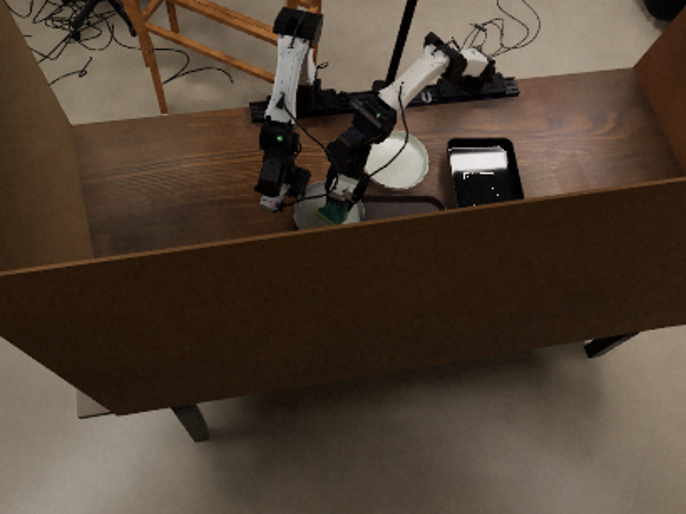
Input: Which has the larger distance to the camera, the spot at pixel x=526, y=508 or the spot at pixel x=333, y=56?
Output: the spot at pixel x=333, y=56
Input: closest to cam between the spot at pixel x=268, y=5 and the spot at pixel x=506, y=449?
Output: the spot at pixel x=506, y=449
Input: Please report the distance between the lens and the spot at pixel x=281, y=253.
Output: roughly 0.78 m
Input: depth from camera for the spot at pixel x=683, y=493
Output: roughly 2.18 m
Input: Tell me the distance from the camera to the spot at pixel x=209, y=91.
Output: roughly 2.71 m
Input: Judging from the image, how far is the spot at pixel x=333, y=56 from the spot at pixel x=683, y=493?
Output: roughly 2.20 m
Input: Now find how far the spot at pixel x=526, y=508 is from the spot at pixel x=268, y=5.
Output: roughly 2.39 m
Input: Can you estimate how far the spot at pixel x=281, y=253 is from the spot at pixel x=506, y=449?
Output: roughly 1.68 m
